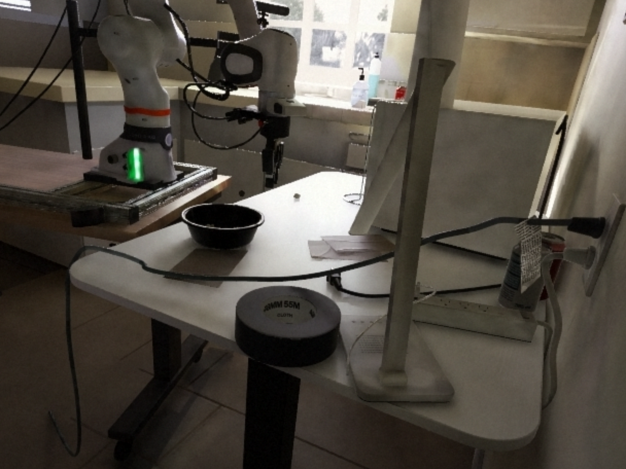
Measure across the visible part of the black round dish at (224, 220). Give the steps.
Actual size ≈ 14.7 cm
Edges: (187, 226), (258, 226)
Size in pixels = 258 − 187 = 71 px
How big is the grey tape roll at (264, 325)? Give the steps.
Actual size ≈ 14.4 cm
Edges: (235, 326), (339, 326)
Size in pixels = 339 − 235 = 104 px
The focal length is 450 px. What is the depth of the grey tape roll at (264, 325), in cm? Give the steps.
Distance from the camera = focal length × actual size / size in pixels = 450 × 14.4 / 104 = 62.3 cm
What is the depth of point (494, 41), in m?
2.18
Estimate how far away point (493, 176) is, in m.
0.97
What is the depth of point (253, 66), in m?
1.02
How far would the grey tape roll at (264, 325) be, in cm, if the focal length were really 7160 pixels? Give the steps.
Distance from the camera = focal length × actual size / size in pixels = 7160 × 14.4 / 104 = 991.4 cm
